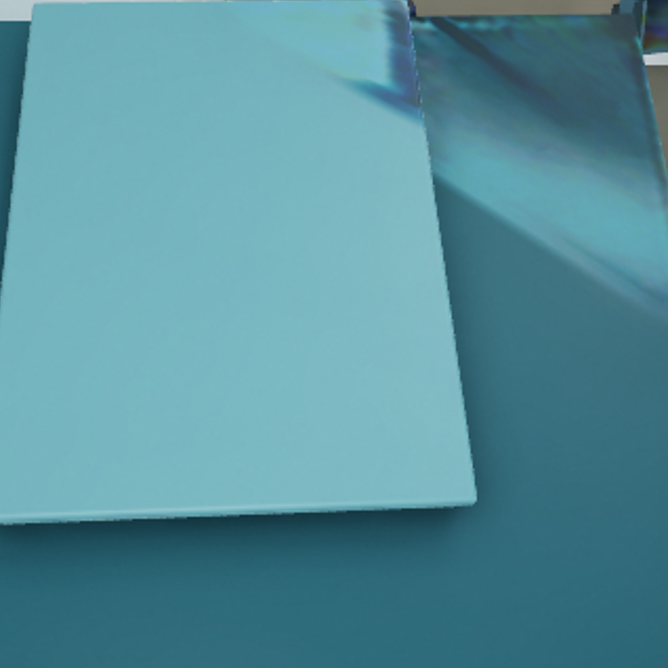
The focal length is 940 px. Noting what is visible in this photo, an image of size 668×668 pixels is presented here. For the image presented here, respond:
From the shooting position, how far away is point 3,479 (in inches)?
17.48

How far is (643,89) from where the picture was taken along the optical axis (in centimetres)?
62.3

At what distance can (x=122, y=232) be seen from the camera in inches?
20.28

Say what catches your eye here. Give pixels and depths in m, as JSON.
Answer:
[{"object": "laptop", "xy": [154, 330], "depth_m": 0.487}]

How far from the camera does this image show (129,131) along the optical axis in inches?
21.60

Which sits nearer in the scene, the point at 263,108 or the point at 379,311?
the point at 379,311

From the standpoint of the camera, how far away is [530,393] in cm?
51.2

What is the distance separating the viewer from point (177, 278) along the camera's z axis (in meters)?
0.503

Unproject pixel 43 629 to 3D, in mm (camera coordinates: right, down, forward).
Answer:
(-138, 140, 437)

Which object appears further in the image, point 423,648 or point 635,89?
point 635,89

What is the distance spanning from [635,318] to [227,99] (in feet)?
0.887

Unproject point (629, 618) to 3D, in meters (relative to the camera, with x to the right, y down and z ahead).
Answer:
(0.143, 0.138, 0.458)

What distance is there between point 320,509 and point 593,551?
0.141 m

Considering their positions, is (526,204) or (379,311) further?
(526,204)

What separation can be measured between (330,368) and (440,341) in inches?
2.36

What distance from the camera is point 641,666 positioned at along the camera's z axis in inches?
17.61

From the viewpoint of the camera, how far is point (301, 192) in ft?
1.756

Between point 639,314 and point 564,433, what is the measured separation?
9.1cm
